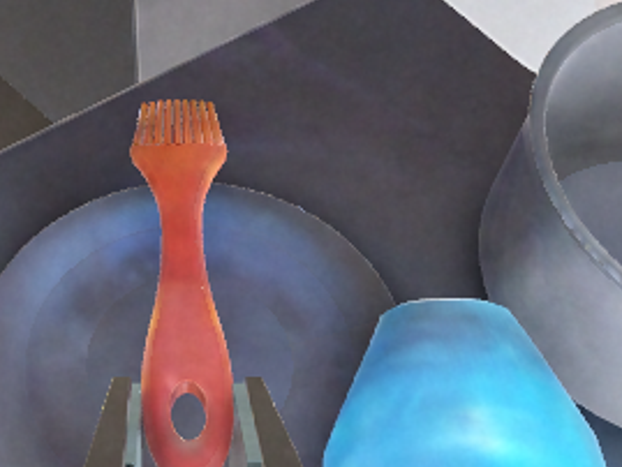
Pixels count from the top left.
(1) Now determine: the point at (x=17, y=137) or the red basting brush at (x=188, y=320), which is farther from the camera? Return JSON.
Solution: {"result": "point at (x=17, y=137)"}
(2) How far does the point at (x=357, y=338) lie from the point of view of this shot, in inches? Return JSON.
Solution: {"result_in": 11.2}
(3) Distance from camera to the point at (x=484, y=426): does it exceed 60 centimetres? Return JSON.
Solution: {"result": false}
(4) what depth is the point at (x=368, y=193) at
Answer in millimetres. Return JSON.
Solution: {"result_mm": 334}
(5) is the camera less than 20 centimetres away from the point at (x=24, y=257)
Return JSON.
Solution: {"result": false}
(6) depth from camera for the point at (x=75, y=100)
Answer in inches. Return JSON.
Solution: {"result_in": 22.9}
